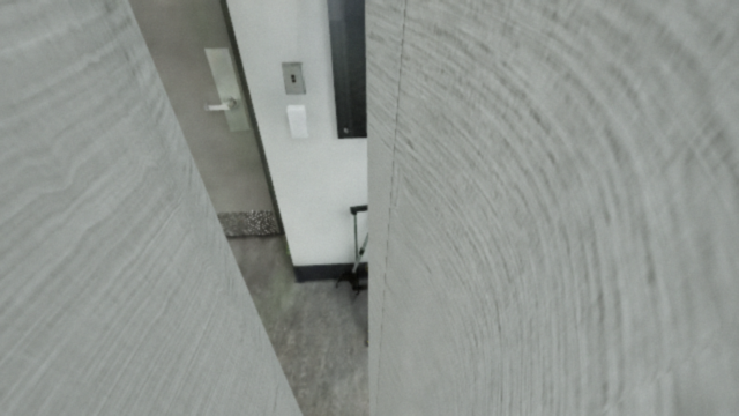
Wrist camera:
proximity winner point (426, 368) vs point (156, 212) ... point (156, 212)
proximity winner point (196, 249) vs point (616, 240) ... point (616, 240)
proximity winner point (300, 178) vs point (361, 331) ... point (300, 178)
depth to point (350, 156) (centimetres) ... 139.0
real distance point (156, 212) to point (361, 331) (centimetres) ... 180.3
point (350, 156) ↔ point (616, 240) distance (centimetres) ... 137.4
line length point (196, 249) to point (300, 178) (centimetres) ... 140.7
